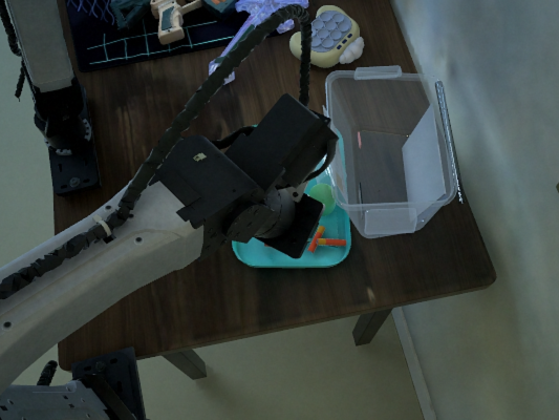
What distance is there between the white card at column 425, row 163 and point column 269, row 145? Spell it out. Forty centimetres
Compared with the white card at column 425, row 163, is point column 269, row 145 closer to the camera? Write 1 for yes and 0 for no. 1
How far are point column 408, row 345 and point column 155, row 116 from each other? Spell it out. Eighty-eight centimetres
